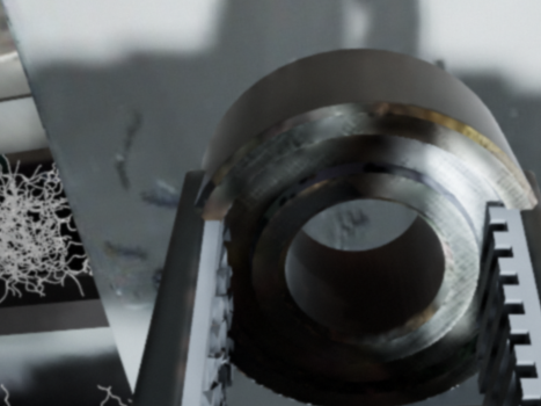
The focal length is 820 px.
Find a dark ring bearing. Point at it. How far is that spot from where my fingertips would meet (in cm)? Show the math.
Where the fingertips would meet: at (357, 225), depth ≈ 12.2 cm
Dark ring bearing: at (321, 338), depth ≈ 11.6 cm
Ahead = object depth - fingertip depth = 11.6 - 12.2 = -0.6 cm
Right of the fingertips ≈ -0.5 cm
Down from the fingertips ≈ 1.5 cm
Straight-line distance = √(ahead² + right² + down²) = √((-0.6)² + (-0.5)² + 1.5²) = 1.7 cm
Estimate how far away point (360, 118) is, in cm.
10.3
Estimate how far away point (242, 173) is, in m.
0.106
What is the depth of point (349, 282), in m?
0.129
